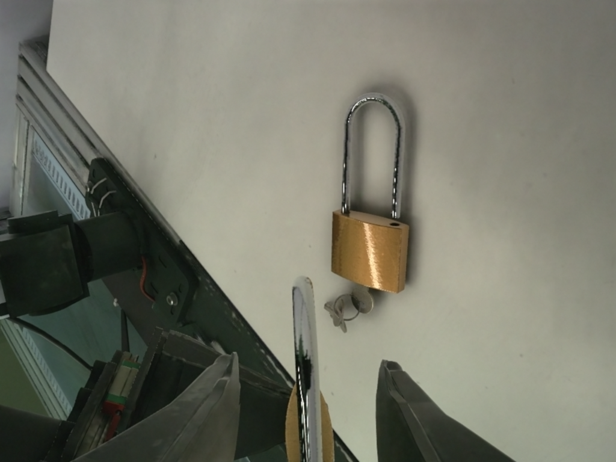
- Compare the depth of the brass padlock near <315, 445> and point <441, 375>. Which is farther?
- Point <441, 375>
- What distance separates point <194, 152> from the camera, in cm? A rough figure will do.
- 49 centimetres
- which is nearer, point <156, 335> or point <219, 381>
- Point <219, 381>
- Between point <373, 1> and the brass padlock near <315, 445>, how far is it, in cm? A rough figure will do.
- 26 centimetres
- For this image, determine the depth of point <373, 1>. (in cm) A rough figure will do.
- 33 centimetres
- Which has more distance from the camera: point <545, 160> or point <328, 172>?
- Point <328, 172>
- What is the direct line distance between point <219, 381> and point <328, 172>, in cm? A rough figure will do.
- 28 centimetres
